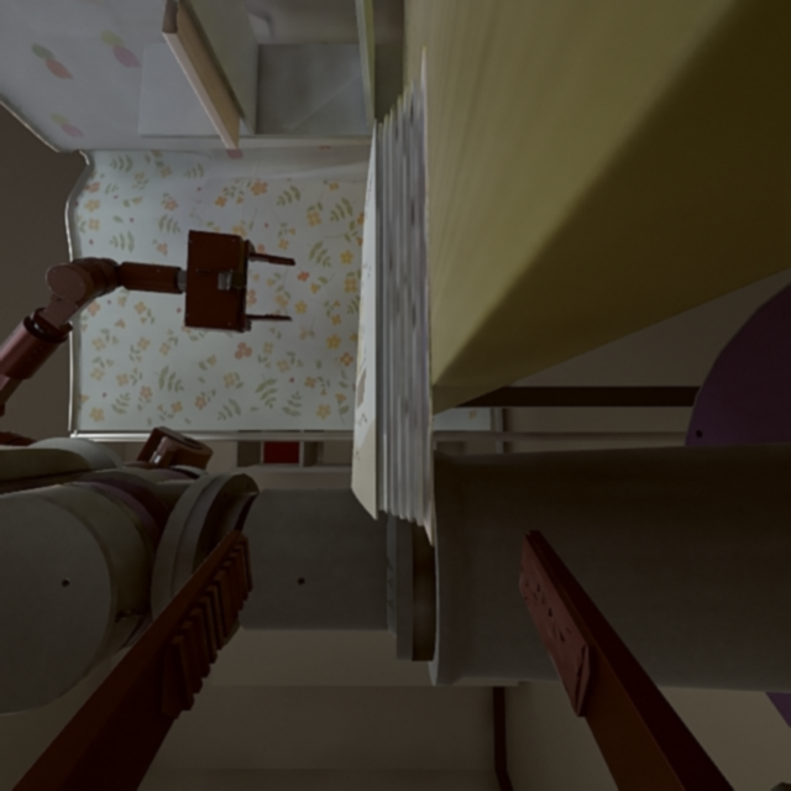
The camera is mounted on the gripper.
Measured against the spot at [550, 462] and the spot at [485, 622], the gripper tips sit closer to the spot at [485, 622].
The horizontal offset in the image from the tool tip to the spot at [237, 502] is eleven centimetres left.
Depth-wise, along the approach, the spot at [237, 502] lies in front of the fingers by fourteen centimetres.
